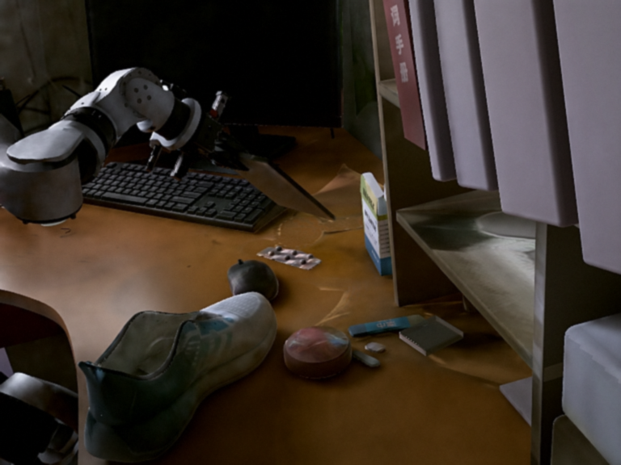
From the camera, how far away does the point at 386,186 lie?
0.844 meters

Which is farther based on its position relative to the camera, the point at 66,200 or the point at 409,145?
the point at 409,145

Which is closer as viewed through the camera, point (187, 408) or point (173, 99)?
point (187, 408)

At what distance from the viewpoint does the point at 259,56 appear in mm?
1271

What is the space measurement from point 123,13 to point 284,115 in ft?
1.255

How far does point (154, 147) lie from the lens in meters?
0.941

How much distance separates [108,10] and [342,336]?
2.902ft

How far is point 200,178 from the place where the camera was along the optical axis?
1308mm

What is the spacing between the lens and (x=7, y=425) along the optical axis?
0.915 m

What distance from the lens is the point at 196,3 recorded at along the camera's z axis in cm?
130.0

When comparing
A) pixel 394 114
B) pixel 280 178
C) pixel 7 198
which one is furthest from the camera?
pixel 280 178

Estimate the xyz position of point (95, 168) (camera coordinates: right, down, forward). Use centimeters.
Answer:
(-21.5, -6.4, 73.2)

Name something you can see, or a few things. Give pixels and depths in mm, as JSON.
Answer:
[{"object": "pill blister pack", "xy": [297, 256], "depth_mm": 1060}, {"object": "white blue shoe", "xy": [168, 351], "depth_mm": 801}, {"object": "flat square case", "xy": [428, 329], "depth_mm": 841}]

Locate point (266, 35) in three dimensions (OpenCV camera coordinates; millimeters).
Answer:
(-76, -338, 1255)

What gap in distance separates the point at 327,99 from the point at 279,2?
0.181m

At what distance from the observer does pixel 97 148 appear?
724 millimetres

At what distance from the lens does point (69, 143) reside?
0.690 m

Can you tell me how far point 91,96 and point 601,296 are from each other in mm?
552
